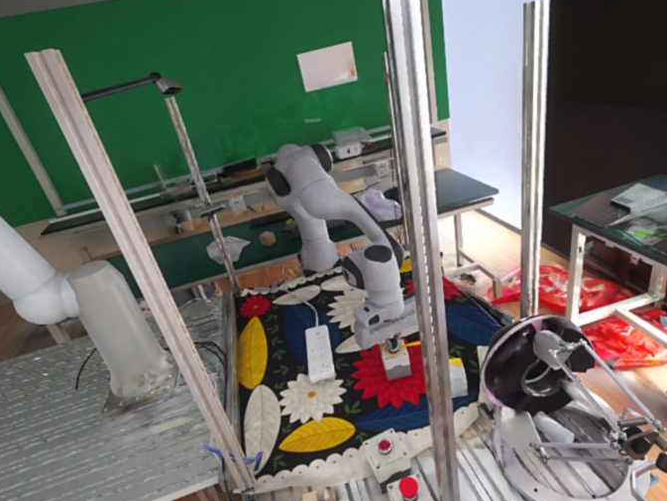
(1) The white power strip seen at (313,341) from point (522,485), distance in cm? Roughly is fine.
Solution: 68 cm
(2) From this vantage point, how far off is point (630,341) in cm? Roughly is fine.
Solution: 191 cm
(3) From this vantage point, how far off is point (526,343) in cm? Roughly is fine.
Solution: 79 cm
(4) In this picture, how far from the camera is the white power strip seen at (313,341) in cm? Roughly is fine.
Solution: 127 cm
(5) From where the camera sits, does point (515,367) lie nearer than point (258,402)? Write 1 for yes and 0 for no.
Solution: 1
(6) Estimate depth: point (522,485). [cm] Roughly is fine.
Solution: 77 cm
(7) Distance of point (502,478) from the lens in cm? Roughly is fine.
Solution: 80 cm
